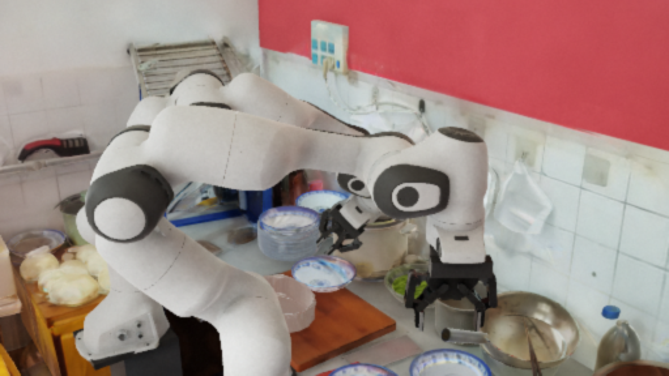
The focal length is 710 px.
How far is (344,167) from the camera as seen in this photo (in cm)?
112.6

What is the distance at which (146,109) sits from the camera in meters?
1.480

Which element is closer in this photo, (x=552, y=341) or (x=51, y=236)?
(x=552, y=341)

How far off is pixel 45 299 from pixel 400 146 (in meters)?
1.361

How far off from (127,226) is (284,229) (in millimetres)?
1106

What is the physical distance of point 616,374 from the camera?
1.415 meters

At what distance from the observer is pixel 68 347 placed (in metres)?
1.983

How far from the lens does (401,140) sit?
3.649 ft

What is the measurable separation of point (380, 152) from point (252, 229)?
4.255ft

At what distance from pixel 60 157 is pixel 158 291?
1364 millimetres

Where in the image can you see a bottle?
(610,346)

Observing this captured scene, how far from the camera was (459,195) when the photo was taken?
1035mm

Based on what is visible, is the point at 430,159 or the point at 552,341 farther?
the point at 552,341

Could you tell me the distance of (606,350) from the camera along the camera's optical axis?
1.456 meters

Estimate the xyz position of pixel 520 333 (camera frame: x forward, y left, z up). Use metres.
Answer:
(1.671, -0.437, -0.342)

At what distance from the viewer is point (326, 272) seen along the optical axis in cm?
198.5

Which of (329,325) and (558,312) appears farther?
(329,325)

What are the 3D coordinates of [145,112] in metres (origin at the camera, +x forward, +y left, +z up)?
(1.478, 0.392, 0.156)
